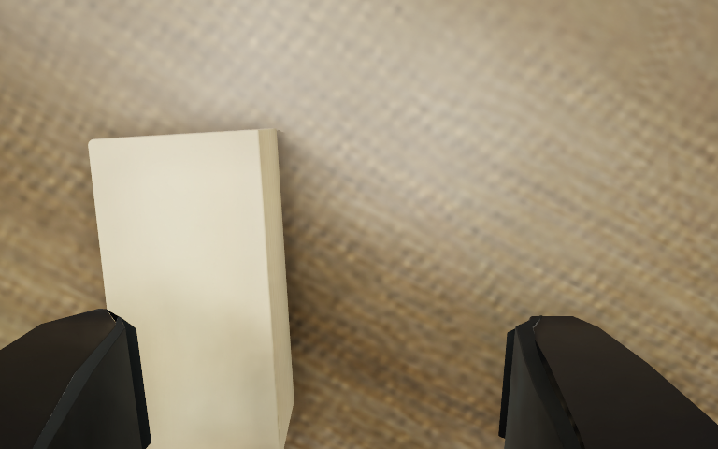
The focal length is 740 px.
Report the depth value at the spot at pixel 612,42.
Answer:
153 millimetres
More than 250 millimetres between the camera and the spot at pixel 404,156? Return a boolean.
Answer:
false
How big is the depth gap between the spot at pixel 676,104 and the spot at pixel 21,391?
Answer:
76 millimetres
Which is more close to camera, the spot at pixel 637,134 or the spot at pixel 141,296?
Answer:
the spot at pixel 141,296
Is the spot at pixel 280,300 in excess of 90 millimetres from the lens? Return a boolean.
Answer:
true
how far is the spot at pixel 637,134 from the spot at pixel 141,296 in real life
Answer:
105 millimetres
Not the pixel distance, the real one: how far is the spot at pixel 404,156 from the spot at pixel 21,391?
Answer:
95 millimetres
